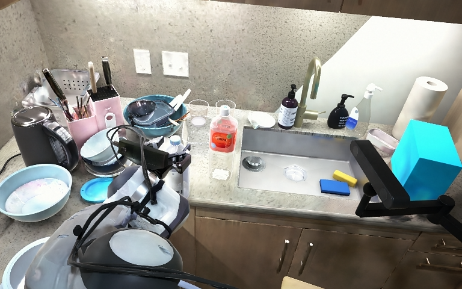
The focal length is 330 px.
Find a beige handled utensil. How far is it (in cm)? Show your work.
Pixel: (94, 84)
Endpoints: (90, 62), (95, 94)
Size in the image = √((95 − 90)² + (94 − 62)²) = 32 px
Physical size ≈ 12.0 cm
Distance from the camera = focal length × physical size / size in the image = 330 × 12.0 / 32 = 123.8 cm
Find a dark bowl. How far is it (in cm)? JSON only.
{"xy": [146, 107], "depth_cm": 137.2}
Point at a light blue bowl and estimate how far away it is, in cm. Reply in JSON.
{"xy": [27, 177], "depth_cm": 109.3}
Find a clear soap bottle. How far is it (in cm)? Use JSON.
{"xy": [363, 118], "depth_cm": 143.7}
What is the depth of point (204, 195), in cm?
117.2
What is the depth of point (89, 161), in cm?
122.6
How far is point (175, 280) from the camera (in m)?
0.33
